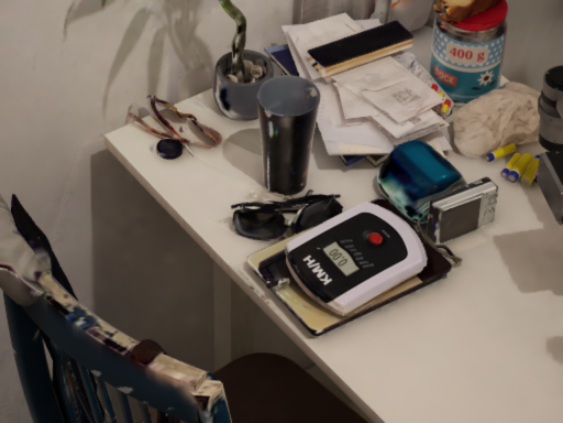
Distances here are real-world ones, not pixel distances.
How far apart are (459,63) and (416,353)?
45.3 cm

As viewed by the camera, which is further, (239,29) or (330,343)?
(239,29)

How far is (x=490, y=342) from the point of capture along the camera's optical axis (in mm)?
2227

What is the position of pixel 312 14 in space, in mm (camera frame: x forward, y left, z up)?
(2626, -43, 267)

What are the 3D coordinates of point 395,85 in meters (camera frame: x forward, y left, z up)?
(2.469, -0.146, 0.161)

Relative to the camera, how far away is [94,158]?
2542 millimetres

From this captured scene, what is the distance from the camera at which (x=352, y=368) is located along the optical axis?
2193 mm

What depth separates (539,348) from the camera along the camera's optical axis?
2220 mm

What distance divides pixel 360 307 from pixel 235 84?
15.31 inches

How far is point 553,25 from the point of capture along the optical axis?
119.26 inches

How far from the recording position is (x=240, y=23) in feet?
7.851

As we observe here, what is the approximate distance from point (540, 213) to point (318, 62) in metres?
0.346

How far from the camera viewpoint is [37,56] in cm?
237.8

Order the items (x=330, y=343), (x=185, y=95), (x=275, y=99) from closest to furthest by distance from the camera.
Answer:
1. (x=330, y=343)
2. (x=275, y=99)
3. (x=185, y=95)

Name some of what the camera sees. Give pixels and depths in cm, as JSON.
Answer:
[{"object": "tall dark cup", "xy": [288, 153], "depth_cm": 234.9}, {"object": "receipt", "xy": [404, 86], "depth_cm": 246.8}, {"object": "black sunglasses", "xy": [266, 228], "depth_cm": 234.2}, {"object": "brown glasses", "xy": [211, 131], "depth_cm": 247.4}, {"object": "board eraser", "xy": [349, 51], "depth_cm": 249.8}, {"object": "cream crumpled cloth", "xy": [511, 105], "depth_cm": 249.2}]

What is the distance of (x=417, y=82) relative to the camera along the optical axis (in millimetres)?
2475

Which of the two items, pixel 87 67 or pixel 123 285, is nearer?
pixel 87 67

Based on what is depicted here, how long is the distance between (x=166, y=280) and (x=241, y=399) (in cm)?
26.7
